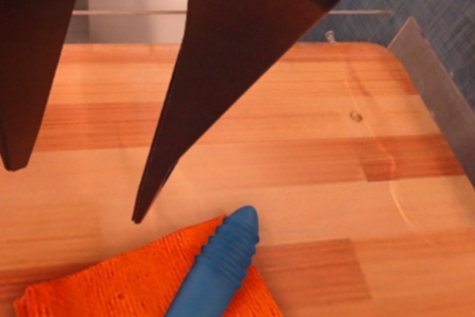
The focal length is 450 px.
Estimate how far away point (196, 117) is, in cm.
10.7
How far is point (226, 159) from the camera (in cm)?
24.6
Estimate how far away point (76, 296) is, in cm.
18.5
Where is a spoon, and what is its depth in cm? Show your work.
Pixel: (207, 307)
Opposite edges: (191, 264), (236, 290)
Span in the image = sqrt((236 - 191)^2 + (290 - 264)^2) = 52 px
True span ≈ 2.2 cm
Distance = focal length * true span / span in the image = 450 * 2.2 / 52 = 19.0 cm
